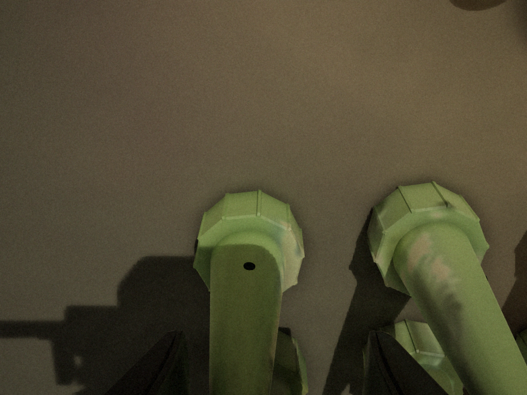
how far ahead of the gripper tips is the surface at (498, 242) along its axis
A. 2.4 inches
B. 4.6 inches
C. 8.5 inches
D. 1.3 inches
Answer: A
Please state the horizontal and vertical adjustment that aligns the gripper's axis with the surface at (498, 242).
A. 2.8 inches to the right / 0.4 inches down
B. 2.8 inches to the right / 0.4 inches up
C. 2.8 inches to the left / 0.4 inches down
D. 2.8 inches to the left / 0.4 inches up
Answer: A
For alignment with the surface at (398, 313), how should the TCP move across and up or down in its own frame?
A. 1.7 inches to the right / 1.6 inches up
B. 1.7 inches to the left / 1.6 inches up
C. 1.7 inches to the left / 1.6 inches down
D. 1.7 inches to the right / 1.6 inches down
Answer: D
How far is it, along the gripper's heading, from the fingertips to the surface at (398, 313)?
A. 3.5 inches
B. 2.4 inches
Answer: B
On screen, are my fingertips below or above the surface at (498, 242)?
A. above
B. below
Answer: B
